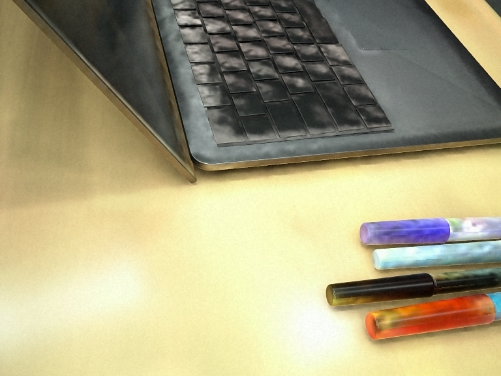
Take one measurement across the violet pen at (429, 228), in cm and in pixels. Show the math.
Actual size ≈ 1.2 cm
Edge pixels: (429, 218), (431, 243)
Apparent size = √((431 − 429)² + (243 − 218)²) = 25 px
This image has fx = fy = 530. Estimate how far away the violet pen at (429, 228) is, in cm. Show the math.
Depth = focal length × actual size ÷ apparent size = 530 × 1.2 ÷ 25 = 25.4 cm
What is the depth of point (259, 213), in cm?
25.8
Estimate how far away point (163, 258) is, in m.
0.234
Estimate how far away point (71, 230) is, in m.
0.237
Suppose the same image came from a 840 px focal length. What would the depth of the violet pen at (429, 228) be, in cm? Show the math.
Depth = focal length × actual size ÷ apparent size = 840 × 1.2 ÷ 25 = 40.3 cm
